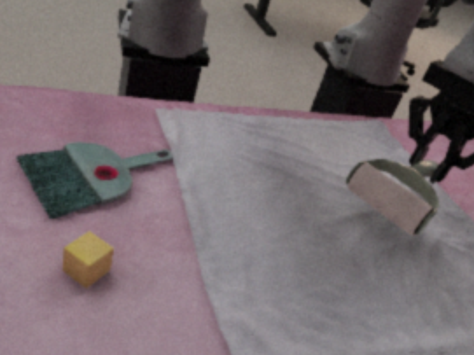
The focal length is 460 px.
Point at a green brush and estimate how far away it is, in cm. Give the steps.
Pixel: (74, 175)
Edge pixels: (33, 188), (169, 150)
Size in the image = sqrt((169 - 33)**2 + (188 - 150)**2) = 141 px
Real size ~ 18.3 cm
Depth = focal length * real size / size in the image = 460 * 18.3 / 141 = 59.7 cm
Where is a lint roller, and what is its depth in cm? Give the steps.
Pixel: (369, 191)
Edge pixels: (360, 197), (439, 197)
Size in the image = 439 - 360 = 79 px
Real size ~ 10.1 cm
Depth = focal length * real size / size in the image = 460 * 10.1 / 79 = 58.8 cm
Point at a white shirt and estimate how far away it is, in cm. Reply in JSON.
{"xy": [354, 285], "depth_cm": 52.3}
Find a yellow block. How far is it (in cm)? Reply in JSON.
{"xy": [84, 254], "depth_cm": 42.7}
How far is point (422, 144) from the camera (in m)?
0.659
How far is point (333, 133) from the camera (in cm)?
82.0
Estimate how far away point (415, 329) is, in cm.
49.3
